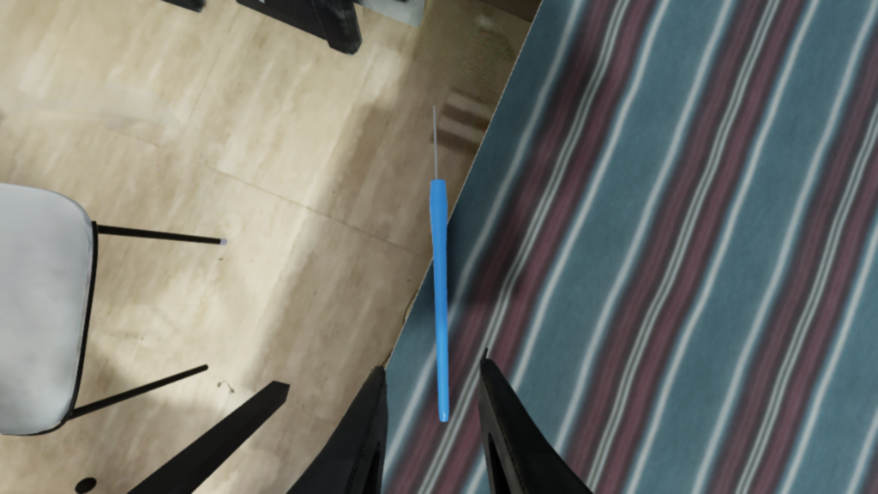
Compute the left/right, up/down and forward/back components of the move to the surface at 439,231, in the hand frame. Roughly is fine. Answer: Right 0.00 m; up 0.02 m; forward 0.06 m.
